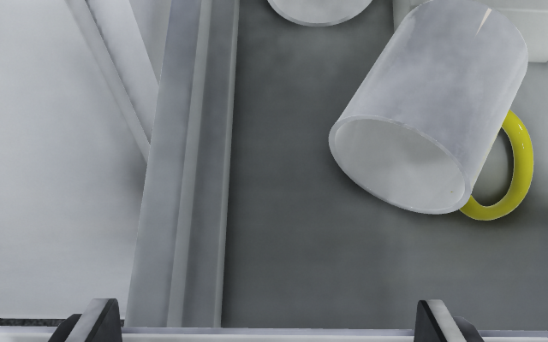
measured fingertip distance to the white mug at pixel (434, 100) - 141 mm
